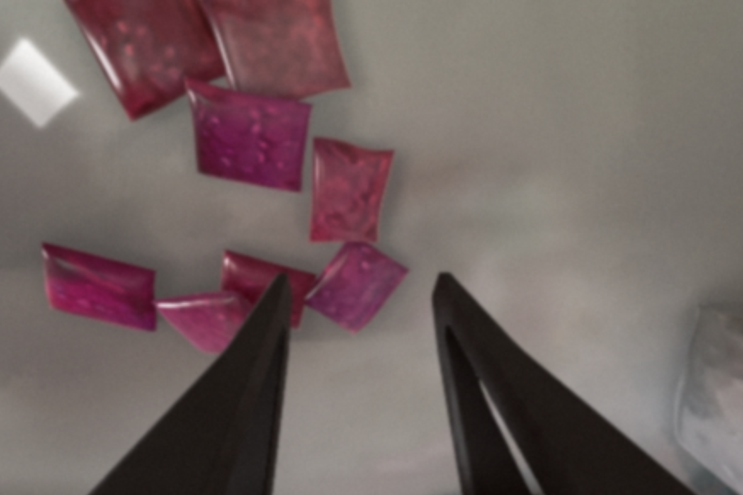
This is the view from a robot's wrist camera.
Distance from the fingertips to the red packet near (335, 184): 0.049 m.
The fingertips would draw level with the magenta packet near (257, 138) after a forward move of 0.049 m.
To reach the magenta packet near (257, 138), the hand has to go left.
